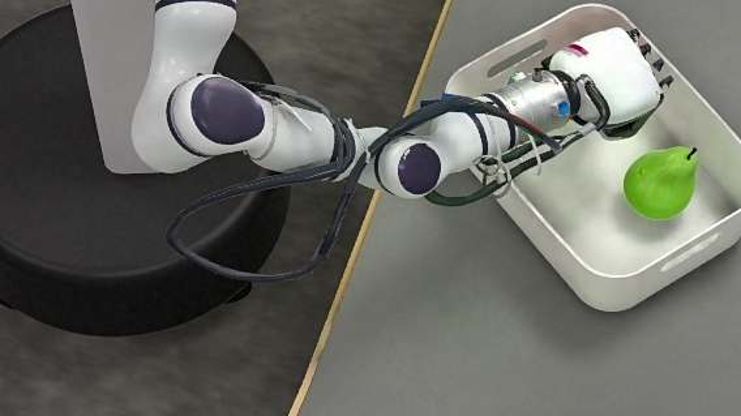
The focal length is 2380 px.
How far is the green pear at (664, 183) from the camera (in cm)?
241.3
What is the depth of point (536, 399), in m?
2.284
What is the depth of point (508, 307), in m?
2.337
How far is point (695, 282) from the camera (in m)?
2.359
